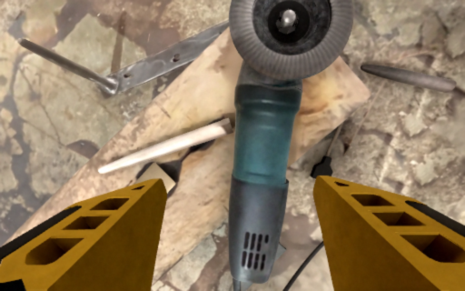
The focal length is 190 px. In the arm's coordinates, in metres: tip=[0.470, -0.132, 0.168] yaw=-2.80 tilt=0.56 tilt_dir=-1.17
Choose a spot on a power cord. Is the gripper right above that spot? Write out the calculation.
Power cord: pixel (321, 246)
Where the gripper would land: (242, 161)
Offset right in the image ≈ 0.144 m
Offset up in the image ≈ -0.192 m
Image right, in the arm's axes = (cos(yaw), sin(yaw)) = (cos(-2.80), sin(-2.80)) = (-0.942, -0.335)
Image up, in the arm's axes = (-sin(yaw), cos(yaw)) = (0.335, -0.942)
Move = offset right × image right + offset up × image up = 0.144 × (-0.942, -0.335) + (-0.192) × (0.335, -0.942) = (-0.200, 0.133) m
New position = tip + move = (0.470, -0.132) + (-0.200, 0.133) = (0.270, 0.001) m
Length of the move = √((-0.200)² + 0.133²) = 0.240 m
Lined up (within 0.02 m)? 0.240 ≥ 0.02, so no
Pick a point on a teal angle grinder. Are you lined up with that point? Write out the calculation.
Teal angle grinder: pixel (260, 219)
Where the gripper would land: (242, 161)
Offset right in the image ≈ 0.016 m
Offset up in the image ≈ -0.056 m
Image right, in the arm's axes = (cos(yaw), sin(yaw)) = (cos(-2.80), sin(-2.80)) = (-0.942, -0.335)
Image up, in the arm's axes = (-sin(yaw), cos(yaw)) = (0.335, -0.942)
Move = offset right × image right + offset up × image up = 0.016 × (-0.942, -0.335) + (-0.056) × (0.335, -0.942) = (-0.034, 0.047) m
New position = tip + move = (0.470, -0.132) + (-0.034, 0.047) = (0.436, -0.085) m
Length of the move = √((-0.034)² + 0.047²) = 0.058 m
Lined up (within 0.02 m)? 0.058 ≥ 0.02, so no
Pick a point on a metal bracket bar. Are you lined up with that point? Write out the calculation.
Metal bracket bar: pixel (119, 85)
Where the gripper would land: (242, 161)
Offset right in the image ≈ -0.257 m
Offset up in the image ≈ 0.134 m
Image right, in the arm's axes = (cos(yaw), sin(yaw)) = (cos(-2.80), sin(-2.80)) = (-0.942, -0.335)
Image up, in the arm's axes = (-sin(yaw), cos(yaw)) = (0.335, -0.942)
Move = offset right × image right + offset up × image up = -0.257 × (-0.942, -0.335) + 0.134 × (0.335, -0.942) = (0.287, -0.040) m
New position = tip + move = (0.470, -0.132) + (0.287, -0.040) = (0.757, -0.172) m
Length of the move = √(0.287² + (-0.040)²) = 0.290 m
Lined up (within 0.02 m)? 0.290 ≥ 0.02, so no
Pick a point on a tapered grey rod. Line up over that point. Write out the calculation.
Tapered grey rod: pixel (440, 82)
Where the gripper would land: (242, 161)
Offset right in the image ≈ 0.342 m
Offset up in the image ≈ 0.111 m
Image right, in the arm's axes = (cos(yaw), sin(yaw)) = (cos(-2.80), sin(-2.80)) = (-0.942, -0.335)
Image up, in the arm's axes = (-sin(yaw), cos(yaw)) = (0.335, -0.942)
Move = offset right × image right + offset up × image up = 0.342 × (-0.942, -0.335) + 0.111 × (0.335, -0.942) = (-0.285, -0.219) m
New position = tip + move = (0.470, -0.132) + (-0.285, -0.219) = (0.185, -0.351) m
Length of the move = √((-0.285)² + (-0.219)²) = 0.359 m
Lined up before moving (within 0.02 m)? 0.359 ≥ 0.02, so no
